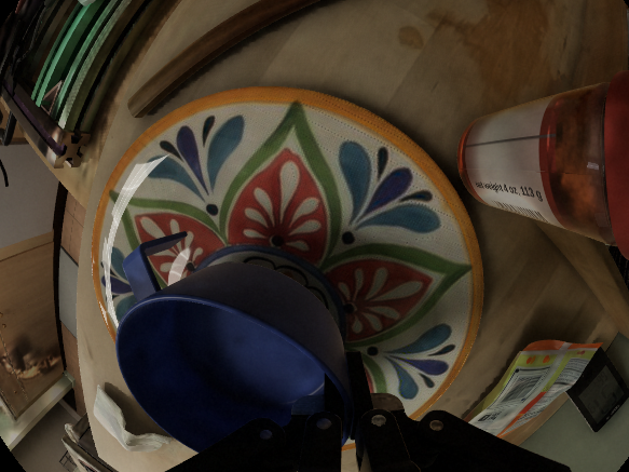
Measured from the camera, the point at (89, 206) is 0.151 m away.
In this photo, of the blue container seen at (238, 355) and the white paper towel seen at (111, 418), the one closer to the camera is the blue container.
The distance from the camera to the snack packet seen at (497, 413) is 0.135 m.
